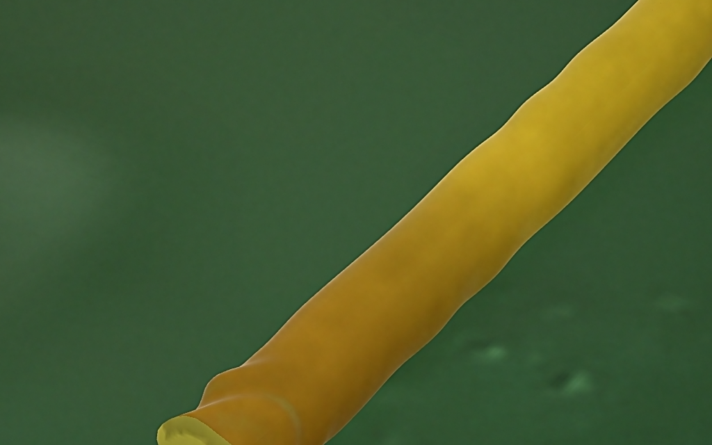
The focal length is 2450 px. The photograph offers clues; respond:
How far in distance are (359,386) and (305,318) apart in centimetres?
2.7

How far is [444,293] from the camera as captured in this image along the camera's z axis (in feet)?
2.547

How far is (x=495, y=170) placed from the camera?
0.811 meters

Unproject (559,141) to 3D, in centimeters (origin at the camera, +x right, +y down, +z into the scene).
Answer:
(6.9, -2.7, 83.0)

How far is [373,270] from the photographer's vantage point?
2.518 feet

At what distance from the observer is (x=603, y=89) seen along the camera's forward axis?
2.802 ft

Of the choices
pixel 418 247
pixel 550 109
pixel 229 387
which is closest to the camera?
pixel 229 387

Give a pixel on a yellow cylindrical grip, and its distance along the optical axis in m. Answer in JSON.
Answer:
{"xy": [494, 222], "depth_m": 0.799}

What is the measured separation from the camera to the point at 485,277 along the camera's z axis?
79.9cm

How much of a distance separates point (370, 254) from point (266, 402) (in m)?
0.080

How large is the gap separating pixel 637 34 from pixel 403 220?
0.137 m

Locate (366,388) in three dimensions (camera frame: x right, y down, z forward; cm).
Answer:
(0.3, 5.1, 74.9)

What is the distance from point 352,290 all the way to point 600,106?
5.46 inches

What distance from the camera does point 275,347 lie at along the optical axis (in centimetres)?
74.1

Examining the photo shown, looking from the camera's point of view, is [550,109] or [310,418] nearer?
[310,418]

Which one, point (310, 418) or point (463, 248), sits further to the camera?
point (463, 248)

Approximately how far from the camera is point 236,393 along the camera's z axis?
0.721 meters

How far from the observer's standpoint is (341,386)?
2.422 feet
